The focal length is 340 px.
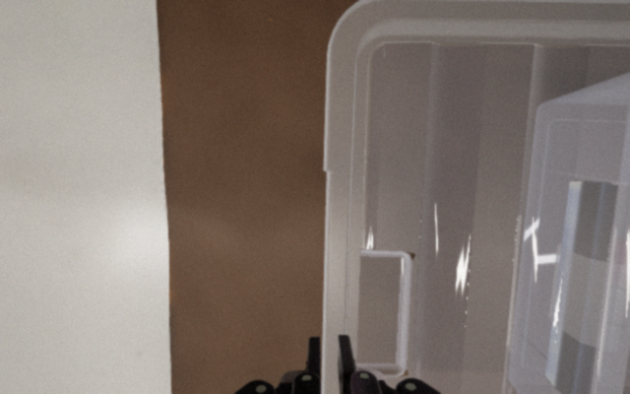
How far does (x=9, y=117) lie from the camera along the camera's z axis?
38.8cm

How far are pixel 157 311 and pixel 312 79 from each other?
333 millimetres

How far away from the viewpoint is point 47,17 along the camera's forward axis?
375mm

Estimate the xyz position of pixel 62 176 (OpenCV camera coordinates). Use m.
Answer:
(-0.293, -0.023, 0.396)

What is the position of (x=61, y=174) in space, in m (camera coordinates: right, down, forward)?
(-0.294, -0.026, 0.396)

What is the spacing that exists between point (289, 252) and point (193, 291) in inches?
4.98

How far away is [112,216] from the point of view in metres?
0.40

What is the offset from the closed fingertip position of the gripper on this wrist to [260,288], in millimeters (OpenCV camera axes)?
(-73, 22, 218)

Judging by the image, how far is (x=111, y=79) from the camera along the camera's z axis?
0.38 meters

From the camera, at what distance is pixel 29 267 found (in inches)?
16.12

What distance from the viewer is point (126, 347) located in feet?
1.39

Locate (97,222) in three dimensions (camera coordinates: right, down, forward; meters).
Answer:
(-0.256, 0.030, 0.403)

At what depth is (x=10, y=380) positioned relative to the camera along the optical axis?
0.43 m

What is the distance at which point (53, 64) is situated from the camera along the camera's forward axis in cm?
38.1

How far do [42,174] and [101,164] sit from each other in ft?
0.23

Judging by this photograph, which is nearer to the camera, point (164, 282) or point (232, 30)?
point (232, 30)

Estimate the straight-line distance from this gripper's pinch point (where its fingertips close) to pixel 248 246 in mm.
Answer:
229

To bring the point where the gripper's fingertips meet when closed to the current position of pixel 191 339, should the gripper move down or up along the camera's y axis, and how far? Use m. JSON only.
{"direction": "down", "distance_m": 0.088}

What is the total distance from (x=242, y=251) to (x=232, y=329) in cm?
9.9

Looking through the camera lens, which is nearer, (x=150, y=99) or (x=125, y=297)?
(x=150, y=99)

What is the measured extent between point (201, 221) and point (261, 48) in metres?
0.21

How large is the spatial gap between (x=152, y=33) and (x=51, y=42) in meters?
0.11

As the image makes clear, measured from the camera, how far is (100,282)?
16.23 inches
